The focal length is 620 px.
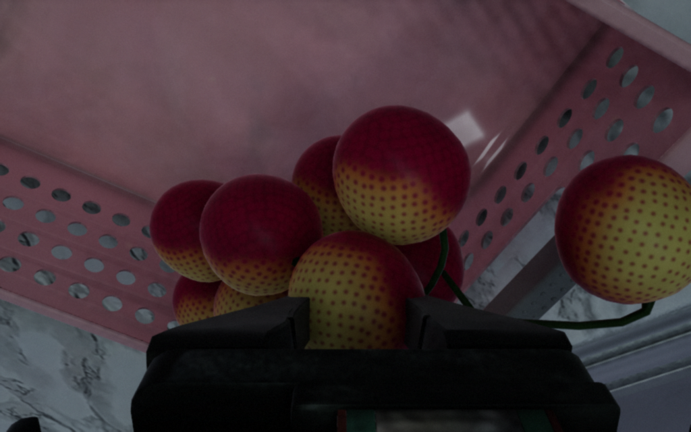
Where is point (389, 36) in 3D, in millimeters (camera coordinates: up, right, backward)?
(75, 18, -257)

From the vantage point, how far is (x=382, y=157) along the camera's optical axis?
14.5cm

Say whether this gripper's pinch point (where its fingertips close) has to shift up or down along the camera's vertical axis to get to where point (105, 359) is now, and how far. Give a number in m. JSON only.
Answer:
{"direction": "down", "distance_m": 0.068}

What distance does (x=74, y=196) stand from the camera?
0.300 meters

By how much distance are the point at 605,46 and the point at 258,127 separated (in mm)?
152

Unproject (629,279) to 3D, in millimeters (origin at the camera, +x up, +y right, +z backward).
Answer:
(-14, 64, -140)

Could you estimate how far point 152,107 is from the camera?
0.287m

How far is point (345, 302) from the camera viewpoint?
140 millimetres

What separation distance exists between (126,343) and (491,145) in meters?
0.184

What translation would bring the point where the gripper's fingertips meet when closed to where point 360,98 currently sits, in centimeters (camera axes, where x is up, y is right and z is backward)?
(7.9, 0.4, -9.6)

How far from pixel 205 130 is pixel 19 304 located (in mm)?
109

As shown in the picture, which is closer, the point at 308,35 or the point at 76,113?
the point at 308,35

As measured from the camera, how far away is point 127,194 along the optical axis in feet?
1.036

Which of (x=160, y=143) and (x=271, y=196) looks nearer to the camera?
(x=271, y=196)

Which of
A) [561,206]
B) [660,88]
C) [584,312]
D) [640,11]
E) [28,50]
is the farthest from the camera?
[584,312]

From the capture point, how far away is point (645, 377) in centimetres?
39.7

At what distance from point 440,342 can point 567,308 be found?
0.266m

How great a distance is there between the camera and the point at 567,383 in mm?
91

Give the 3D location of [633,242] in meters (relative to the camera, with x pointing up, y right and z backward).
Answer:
(-0.006, 0.064, -0.137)

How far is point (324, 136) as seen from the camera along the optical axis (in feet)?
0.947

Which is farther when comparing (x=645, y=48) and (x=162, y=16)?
(x=162, y=16)

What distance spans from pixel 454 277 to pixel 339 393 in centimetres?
11.6

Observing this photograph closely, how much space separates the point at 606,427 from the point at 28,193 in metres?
0.276

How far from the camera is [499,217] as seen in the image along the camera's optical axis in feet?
0.885

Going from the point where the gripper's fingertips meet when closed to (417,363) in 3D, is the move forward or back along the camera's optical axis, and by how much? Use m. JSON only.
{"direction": "back", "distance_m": 0.084}

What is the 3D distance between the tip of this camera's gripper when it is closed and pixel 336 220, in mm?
27

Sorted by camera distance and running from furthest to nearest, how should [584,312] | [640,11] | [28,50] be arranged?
[584,312], [28,50], [640,11]
